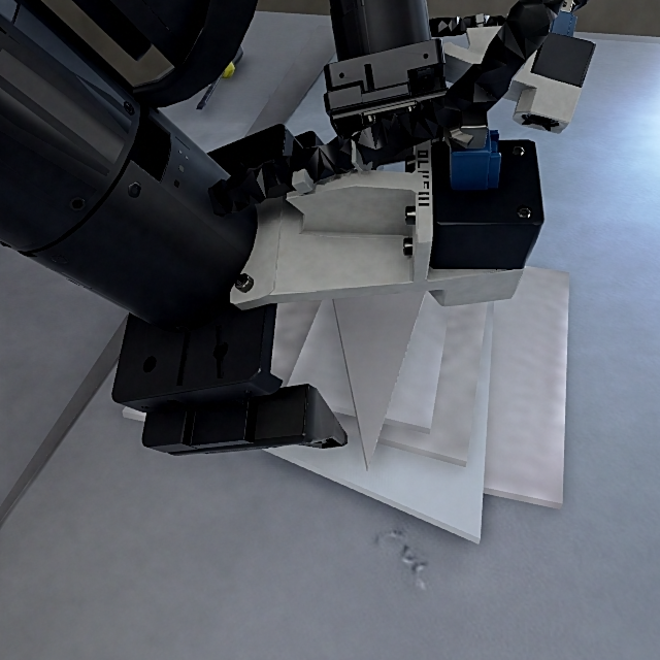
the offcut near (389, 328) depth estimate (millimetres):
322
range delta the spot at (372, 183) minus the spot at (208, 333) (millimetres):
-28
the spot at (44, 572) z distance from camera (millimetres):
232
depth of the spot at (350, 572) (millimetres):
235
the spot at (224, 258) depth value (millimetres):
183
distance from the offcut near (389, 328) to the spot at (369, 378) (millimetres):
42
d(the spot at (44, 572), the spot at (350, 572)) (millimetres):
119
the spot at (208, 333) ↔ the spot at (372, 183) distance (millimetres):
72
